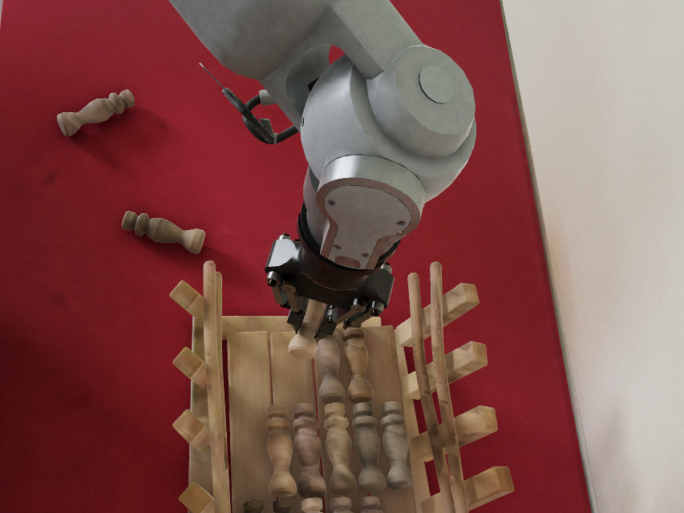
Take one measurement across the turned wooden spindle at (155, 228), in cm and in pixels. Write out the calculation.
Actual size ≈ 7.7 cm
Opposite edges: (122, 219), (202, 243)
Size in the image = √((202 - 122)² + (243 - 219)²) = 84 px
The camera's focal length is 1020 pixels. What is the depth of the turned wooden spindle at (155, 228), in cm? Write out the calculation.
Depth = focal length × actual size / size in the image = 1020 × 7.7 / 84 = 93.5 cm
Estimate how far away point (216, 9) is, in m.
0.555
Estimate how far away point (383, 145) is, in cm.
53.2
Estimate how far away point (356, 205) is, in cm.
54.1
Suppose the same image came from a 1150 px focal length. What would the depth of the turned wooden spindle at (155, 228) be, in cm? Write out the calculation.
Depth = focal length × actual size / size in the image = 1150 × 7.7 / 84 = 105.4 cm
